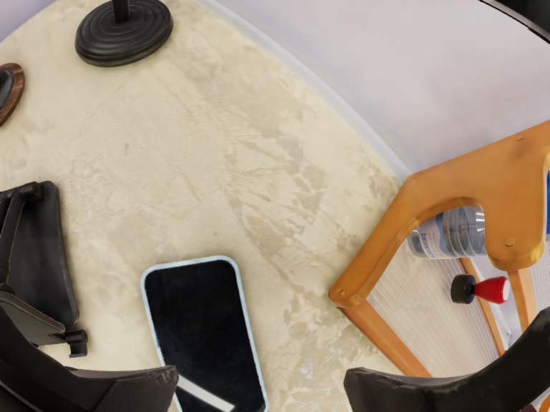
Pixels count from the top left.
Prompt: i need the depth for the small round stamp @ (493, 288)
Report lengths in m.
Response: It's roughly 0.203m from the lens.

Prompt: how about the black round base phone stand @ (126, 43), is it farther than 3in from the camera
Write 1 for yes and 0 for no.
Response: 1

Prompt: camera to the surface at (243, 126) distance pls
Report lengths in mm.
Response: Maybe 225mm.

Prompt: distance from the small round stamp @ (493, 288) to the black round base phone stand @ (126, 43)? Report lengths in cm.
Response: My estimate is 46.8cm.

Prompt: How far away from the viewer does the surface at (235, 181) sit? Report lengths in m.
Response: The surface at (235, 181) sits about 0.213m away.

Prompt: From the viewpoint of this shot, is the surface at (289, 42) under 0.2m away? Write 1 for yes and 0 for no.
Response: 0

